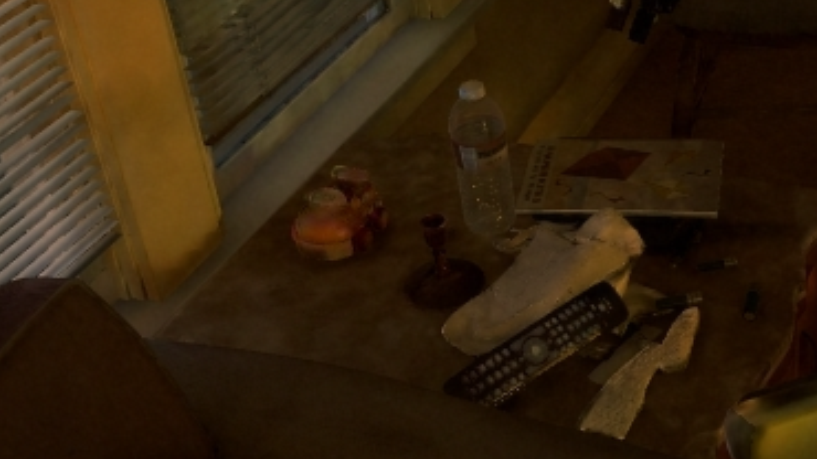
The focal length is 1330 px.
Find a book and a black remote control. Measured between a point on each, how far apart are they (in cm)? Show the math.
Book: at (672, 186), depth ≈ 151.8 cm
Black remote control: at (478, 382), depth ≈ 130.7 cm
Difference in the image plane ≈ 28.4 cm
Depth difference = 151.8 − 130.7 = 21.1 cm
Distance = √(difference in the image plane² + depth difference²) = √(28.4² + 21.1²) = 35.4 cm
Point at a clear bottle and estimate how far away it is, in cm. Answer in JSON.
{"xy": [486, 155], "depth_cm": 151.0}
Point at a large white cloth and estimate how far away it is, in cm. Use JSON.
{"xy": [555, 254], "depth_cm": 142.8}
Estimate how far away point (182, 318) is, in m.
1.509
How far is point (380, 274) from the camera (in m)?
1.536
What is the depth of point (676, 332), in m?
1.371
